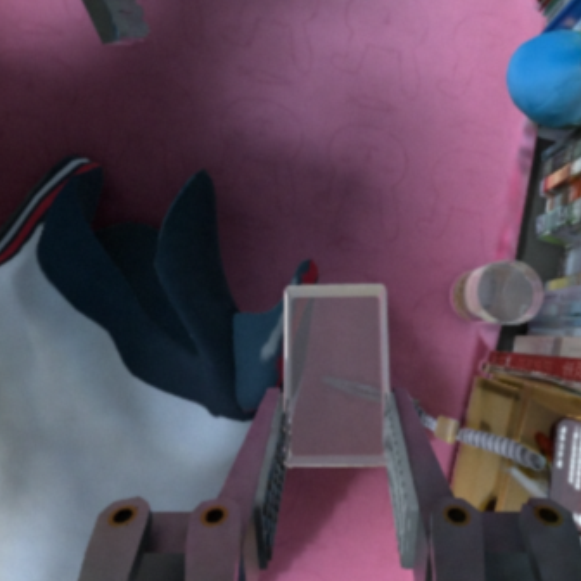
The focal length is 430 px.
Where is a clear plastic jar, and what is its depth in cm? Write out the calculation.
Position in the image: (509, 300)
Opposite edges: (449, 292), (544, 292)
Span in the image = 544 - 449 = 95 px
Actual span: about 7.9 cm
Depth = focal length * actual span / span in the image = 430 * 7.9 / 95 = 35.8 cm
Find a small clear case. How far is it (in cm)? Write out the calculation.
Position in the image: (353, 429)
Opposite edges: (337, 285), (337, 466)
Span in the image = 466 - 285 = 181 px
Actual span: about 6.1 cm
Depth = focal length * actual span / span in the image = 430 * 6.1 / 181 = 14.5 cm
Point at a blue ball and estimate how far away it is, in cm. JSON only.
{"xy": [552, 64], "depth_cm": 31.8}
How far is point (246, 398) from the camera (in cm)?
24.9
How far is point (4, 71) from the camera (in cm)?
36.7
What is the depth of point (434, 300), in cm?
40.0
